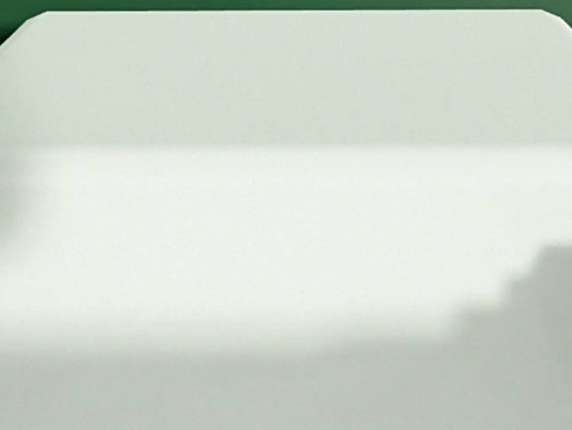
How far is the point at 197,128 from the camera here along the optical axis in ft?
0.24

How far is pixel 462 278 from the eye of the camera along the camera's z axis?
0.07 metres

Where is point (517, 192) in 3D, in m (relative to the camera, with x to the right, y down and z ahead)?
(0.014, -0.001, 0.070)

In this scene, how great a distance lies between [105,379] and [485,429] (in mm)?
24

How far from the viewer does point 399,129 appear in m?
0.07

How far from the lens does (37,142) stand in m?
0.07

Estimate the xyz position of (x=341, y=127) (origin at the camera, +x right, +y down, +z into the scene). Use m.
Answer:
(0.003, -0.005, 0.074)

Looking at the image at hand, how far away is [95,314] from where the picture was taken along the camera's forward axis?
0.07 m

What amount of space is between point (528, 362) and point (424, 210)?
0.48 inches

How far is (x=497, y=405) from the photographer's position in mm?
75

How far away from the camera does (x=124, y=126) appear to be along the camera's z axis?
0.246ft

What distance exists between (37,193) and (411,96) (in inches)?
1.03

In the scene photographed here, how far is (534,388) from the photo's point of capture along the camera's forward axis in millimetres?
75

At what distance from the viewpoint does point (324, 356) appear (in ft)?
0.24

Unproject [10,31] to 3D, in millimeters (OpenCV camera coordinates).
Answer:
(-38, -25, 167)
